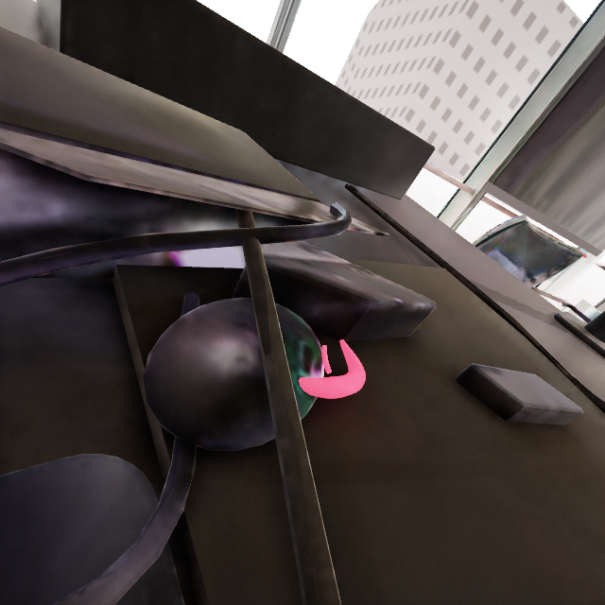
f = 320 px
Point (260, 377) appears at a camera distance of eight centimetres.
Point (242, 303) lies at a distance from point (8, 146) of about seven centimetres.
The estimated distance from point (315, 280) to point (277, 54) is twenty-seven centimetres.
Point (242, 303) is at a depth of ten centimetres.
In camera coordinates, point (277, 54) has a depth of twenty-eight centimetres.
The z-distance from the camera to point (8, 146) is seven centimetres.
